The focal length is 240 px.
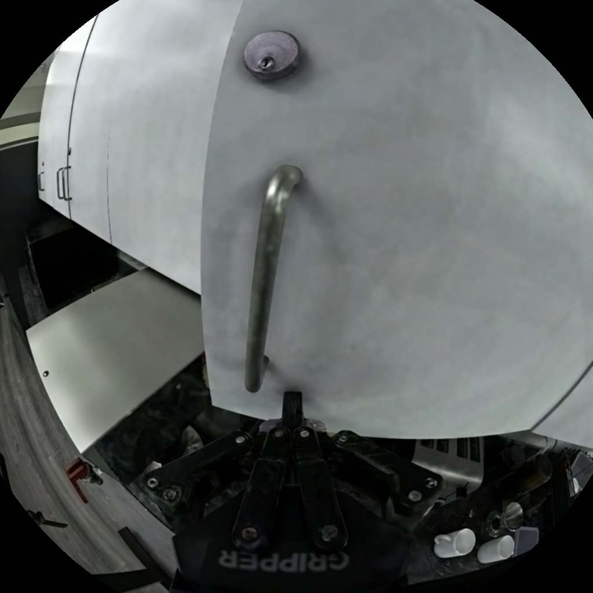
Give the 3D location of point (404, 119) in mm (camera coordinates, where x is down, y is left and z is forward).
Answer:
(-68, -42, 67)

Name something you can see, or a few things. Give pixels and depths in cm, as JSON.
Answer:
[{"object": "door", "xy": [90, 147], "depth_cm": 32.2}]

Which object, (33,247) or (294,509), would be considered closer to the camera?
(294,509)

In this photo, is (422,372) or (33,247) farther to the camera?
(33,247)

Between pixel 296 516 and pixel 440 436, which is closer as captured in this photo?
pixel 296 516

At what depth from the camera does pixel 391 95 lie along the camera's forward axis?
0.063 metres

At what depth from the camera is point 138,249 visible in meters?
0.345

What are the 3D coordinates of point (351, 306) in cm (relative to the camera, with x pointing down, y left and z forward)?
(0.5, -2.7, 11.2)

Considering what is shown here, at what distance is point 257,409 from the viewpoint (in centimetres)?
16.9

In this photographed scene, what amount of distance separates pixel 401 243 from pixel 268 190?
6.1 cm

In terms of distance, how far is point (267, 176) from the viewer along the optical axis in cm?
8.7

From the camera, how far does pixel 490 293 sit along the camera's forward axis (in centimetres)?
9.7

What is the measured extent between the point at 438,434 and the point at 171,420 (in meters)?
0.278

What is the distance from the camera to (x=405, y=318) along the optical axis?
11.2cm

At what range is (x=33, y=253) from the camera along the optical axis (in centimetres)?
56.3

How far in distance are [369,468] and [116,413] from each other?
202 millimetres

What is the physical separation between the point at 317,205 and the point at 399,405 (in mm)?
145

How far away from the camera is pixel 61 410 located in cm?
12.2
